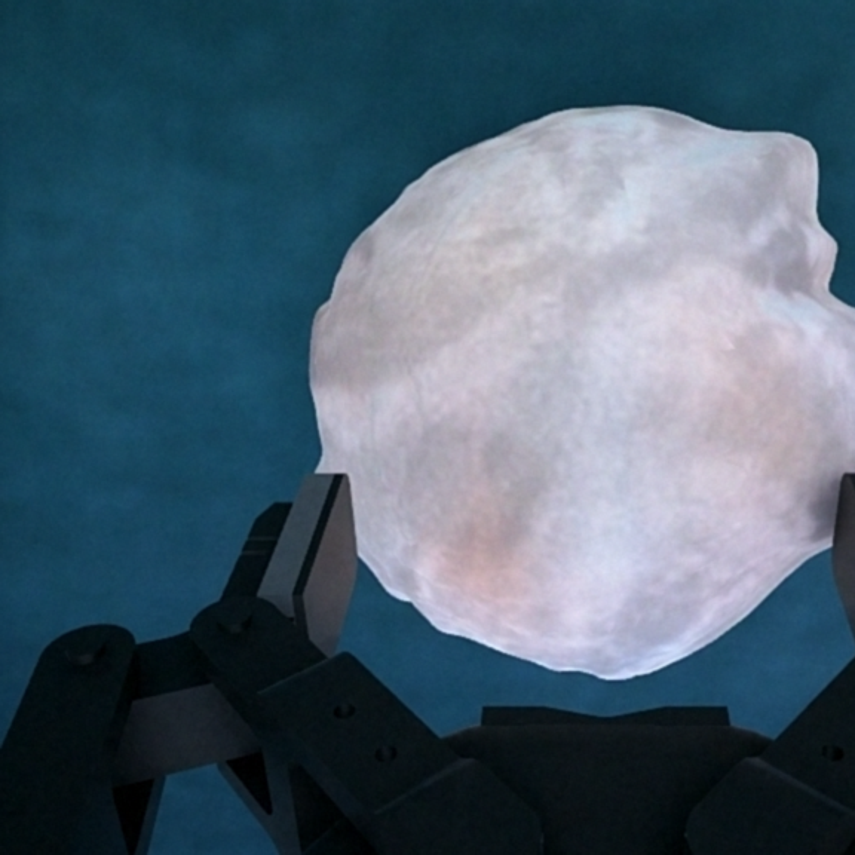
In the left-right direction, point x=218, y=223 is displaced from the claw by 8.7 centimeters to the left.
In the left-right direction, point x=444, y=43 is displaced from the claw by 3.2 centimeters to the left.
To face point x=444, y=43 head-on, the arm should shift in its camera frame up.
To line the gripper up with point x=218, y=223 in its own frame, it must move 2.5 centimeters up.
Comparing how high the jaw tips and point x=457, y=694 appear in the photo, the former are higher.
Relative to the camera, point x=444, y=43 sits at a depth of 24.6 centimeters.
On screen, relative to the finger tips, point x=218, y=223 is higher.
